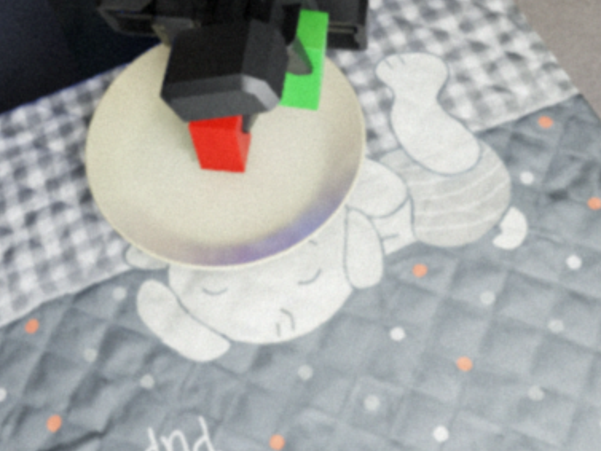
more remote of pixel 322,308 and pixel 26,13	Pixel 26,13.
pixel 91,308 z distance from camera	70.6cm.
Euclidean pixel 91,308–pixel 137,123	14.4cm.
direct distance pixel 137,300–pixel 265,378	10.4cm.
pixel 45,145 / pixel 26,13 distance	20.2cm.
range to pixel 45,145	76.6cm.
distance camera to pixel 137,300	70.6cm.
